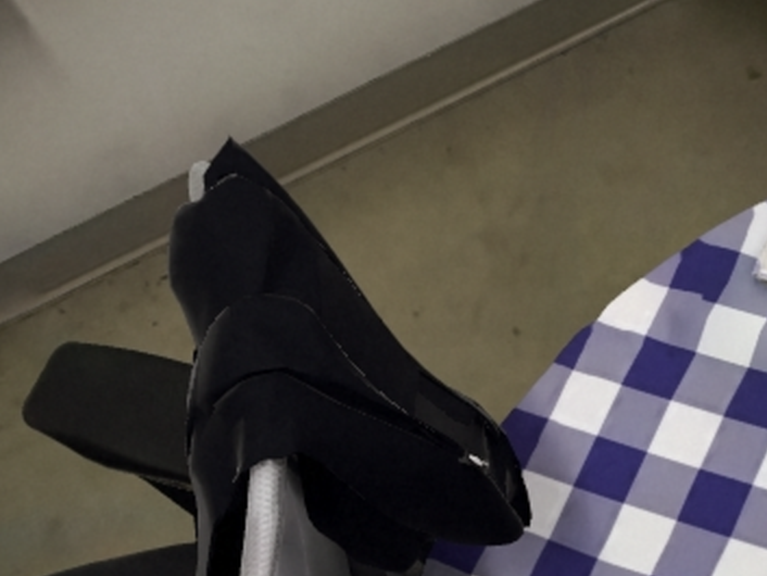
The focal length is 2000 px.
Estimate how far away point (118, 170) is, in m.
2.51
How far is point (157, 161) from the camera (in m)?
2.52
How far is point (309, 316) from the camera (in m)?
1.12
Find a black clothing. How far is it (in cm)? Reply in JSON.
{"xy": [244, 274], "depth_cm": 113.3}
